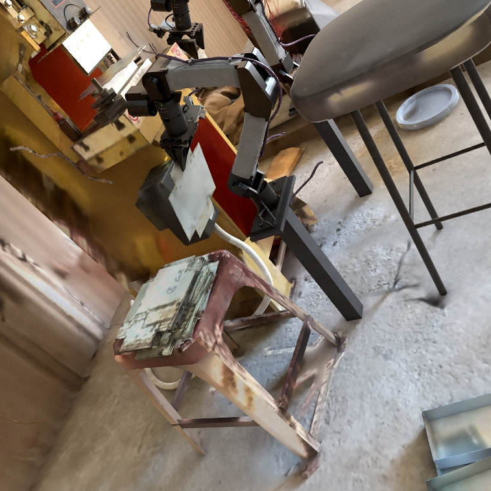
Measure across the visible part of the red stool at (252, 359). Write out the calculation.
True span ≈ 52.7 cm
Endpoints: (180, 433), (303, 309)
Apparent span = √((303 - 180)² + (433 - 309)²) = 175 px
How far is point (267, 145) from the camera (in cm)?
271.9
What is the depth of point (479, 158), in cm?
177.3
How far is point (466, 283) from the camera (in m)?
1.446
